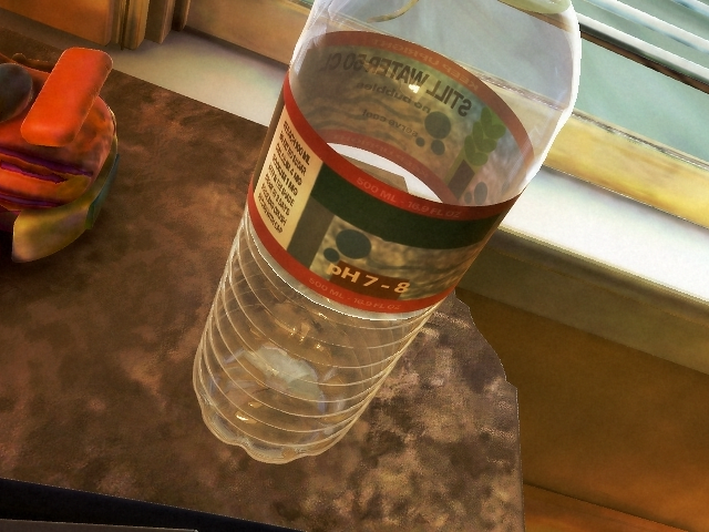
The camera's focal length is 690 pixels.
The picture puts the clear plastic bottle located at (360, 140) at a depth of 13.9 centimeters.
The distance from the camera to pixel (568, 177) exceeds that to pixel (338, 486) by 28.0 centimeters.
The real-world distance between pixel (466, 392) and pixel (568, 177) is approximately 28.6 centimeters.
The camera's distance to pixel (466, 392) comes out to 29.2 centimeters.
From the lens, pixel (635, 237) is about 50.1 centimeters away.
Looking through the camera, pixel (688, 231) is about 53.2 centimeters away.
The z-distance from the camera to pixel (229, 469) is 23.3 centimeters.
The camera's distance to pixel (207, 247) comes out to 29.4 centimeters.
